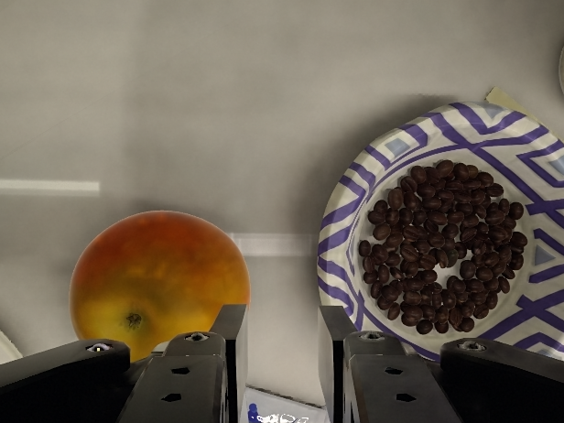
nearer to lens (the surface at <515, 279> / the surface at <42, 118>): the surface at <42, 118>
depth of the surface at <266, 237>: 25.0 cm
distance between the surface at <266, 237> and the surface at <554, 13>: 20.5 cm
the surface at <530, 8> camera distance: 26.7 cm
